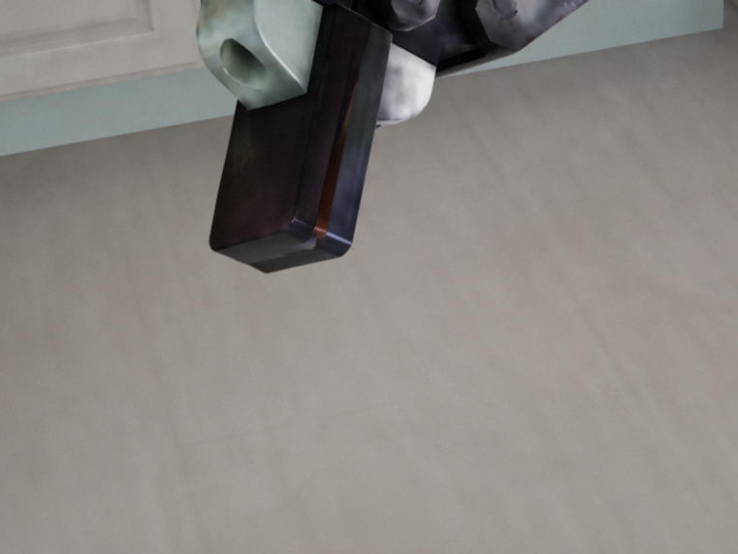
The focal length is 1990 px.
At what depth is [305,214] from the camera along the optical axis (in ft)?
0.965

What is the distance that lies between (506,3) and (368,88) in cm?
3.3

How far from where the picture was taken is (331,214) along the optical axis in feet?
0.974

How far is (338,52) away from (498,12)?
0.109ft

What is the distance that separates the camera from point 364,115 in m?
0.304

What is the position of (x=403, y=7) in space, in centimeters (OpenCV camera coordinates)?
(0.5, -4.2, 30.9)

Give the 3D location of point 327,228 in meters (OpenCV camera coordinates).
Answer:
(-0.006, -0.007, 0.296)

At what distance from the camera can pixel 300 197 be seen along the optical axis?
29.4cm

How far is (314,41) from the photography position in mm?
304

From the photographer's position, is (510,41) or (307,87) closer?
(307,87)

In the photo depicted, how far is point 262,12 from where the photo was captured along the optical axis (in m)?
0.298

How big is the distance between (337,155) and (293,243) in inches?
0.59

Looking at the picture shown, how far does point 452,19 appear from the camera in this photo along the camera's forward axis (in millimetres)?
323

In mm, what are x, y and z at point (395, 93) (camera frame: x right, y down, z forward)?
(4, -29, 313)

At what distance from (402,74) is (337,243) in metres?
0.033

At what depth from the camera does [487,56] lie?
0.325 m

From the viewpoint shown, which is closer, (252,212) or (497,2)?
(252,212)

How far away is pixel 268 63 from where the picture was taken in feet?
0.986

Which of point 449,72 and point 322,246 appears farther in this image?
point 449,72

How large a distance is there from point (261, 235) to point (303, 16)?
34mm

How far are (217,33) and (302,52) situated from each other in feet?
0.045
